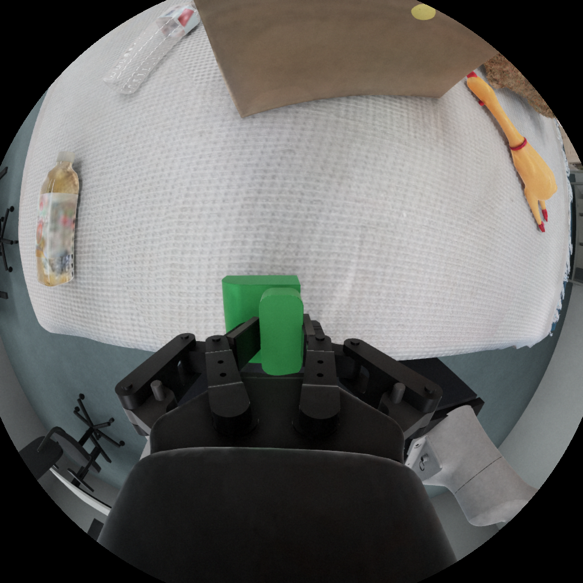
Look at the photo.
**Question:** How far off is the amber drink bottle located at (53,271) from point (481,307)? Tell me briefly.
**Answer:** approx 631 mm

**Question:** Compute the norm of the vector from point (222,336) to point (331,143). Tell me briefly.
**Answer:** It comes to 218 mm.

**Question:** camera to the amber drink bottle located at (53,271) distance pls
Tell me briefly.
**Answer:** 169 mm from the camera.

**Question:** So how far away from us is point (230,137) in this picture? Tell me briefly.
**Answer:** Somewhere near 190 mm.

